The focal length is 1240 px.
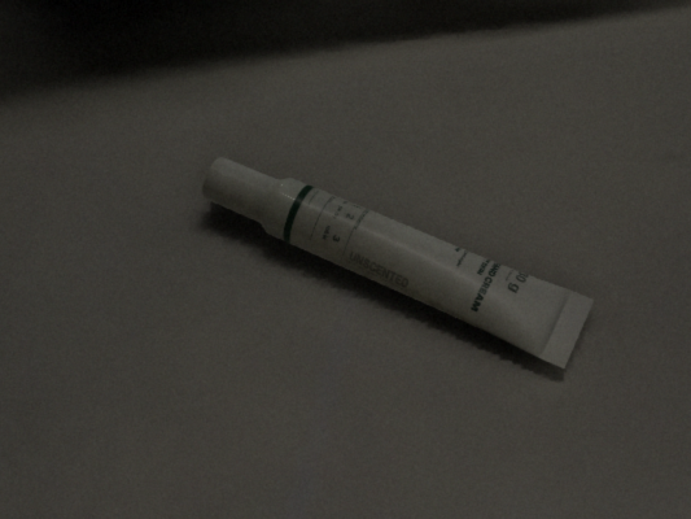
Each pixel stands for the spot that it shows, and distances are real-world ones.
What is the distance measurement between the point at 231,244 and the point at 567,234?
0.125 m

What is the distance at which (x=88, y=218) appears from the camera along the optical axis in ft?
1.498

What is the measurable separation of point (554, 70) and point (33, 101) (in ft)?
0.707

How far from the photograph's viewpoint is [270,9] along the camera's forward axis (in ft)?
1.780

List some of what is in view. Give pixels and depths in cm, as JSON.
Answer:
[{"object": "white tube", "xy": [469, 283], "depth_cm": 42.5}]

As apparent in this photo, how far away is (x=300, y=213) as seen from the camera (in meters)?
0.434

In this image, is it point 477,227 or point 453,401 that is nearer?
point 453,401

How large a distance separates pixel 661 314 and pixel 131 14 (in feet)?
0.847

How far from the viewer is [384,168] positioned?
1.579 ft

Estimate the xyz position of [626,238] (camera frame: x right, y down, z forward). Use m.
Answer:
(0.105, -0.008, 0.463)

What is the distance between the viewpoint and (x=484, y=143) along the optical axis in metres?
0.493

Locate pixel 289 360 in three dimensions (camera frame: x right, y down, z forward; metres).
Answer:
(-0.019, 0.034, 0.419)

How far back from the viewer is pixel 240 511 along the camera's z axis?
0.380 m

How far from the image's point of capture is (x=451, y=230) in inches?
18.16

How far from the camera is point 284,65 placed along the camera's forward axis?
20.41 inches

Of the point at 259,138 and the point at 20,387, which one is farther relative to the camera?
the point at 259,138

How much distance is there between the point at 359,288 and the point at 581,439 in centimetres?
9.4

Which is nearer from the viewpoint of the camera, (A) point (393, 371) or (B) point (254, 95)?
(A) point (393, 371)
